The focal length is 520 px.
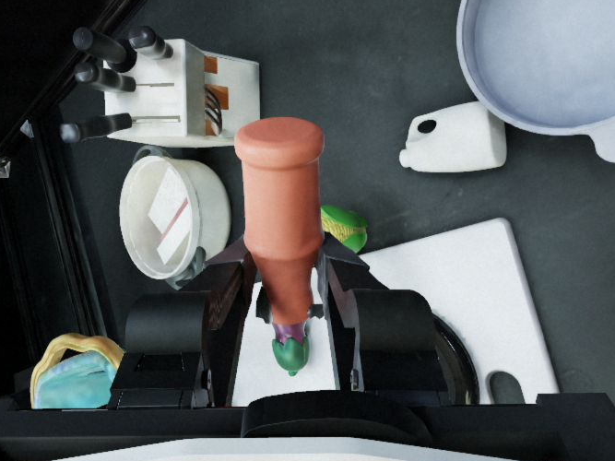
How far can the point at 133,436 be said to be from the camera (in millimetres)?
110

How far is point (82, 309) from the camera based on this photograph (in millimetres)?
690

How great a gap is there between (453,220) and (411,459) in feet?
0.949

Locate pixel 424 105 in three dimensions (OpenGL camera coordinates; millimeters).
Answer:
(83, 89, -371)

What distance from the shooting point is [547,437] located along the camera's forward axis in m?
0.112

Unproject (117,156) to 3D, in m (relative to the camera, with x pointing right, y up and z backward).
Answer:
(-0.231, 0.090, -0.629)

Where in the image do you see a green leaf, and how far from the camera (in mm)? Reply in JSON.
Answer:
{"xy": [339, 213], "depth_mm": 380}

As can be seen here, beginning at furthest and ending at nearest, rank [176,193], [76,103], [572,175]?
1. [76,103]
2. [176,193]
3. [572,175]

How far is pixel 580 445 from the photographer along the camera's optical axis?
0.108 m

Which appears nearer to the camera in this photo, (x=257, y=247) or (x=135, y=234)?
(x=257, y=247)

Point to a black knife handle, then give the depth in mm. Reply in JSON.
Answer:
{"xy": [109, 122], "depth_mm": 353}

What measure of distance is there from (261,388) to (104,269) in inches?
11.56

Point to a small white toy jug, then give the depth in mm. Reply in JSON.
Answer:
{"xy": [463, 132], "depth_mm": 326}

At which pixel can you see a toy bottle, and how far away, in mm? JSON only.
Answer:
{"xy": [278, 173], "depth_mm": 164}

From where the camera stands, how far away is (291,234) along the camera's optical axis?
17.5 centimetres

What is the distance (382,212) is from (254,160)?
251 mm

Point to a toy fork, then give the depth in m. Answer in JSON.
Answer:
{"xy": [218, 128], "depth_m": 0.394}

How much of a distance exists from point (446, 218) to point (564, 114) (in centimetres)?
10.3

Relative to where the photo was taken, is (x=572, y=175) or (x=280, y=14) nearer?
(x=572, y=175)

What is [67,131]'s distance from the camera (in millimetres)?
328

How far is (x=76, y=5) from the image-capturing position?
57.0cm

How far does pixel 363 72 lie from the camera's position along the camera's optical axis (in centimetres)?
40.0
